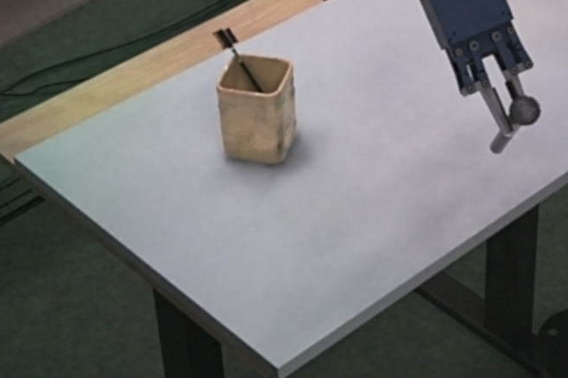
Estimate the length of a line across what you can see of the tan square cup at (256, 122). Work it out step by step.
True size ≈ 13.3 cm
Opposite edges: (253, 54), (259, 161)
Size in pixels = √((259 - 253)² + (161 - 54)²) = 107 px
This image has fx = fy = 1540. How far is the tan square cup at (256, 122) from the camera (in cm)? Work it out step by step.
Depth = focal length · true size / size in pixels = 1540 · 13.3 / 107 = 191.4 cm
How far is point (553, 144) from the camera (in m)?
1.952
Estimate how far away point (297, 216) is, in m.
1.831
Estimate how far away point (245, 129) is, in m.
1.877
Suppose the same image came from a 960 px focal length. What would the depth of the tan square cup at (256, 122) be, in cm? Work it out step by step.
Depth = focal length · true size / size in pixels = 960 · 13.3 / 107 = 119.3 cm
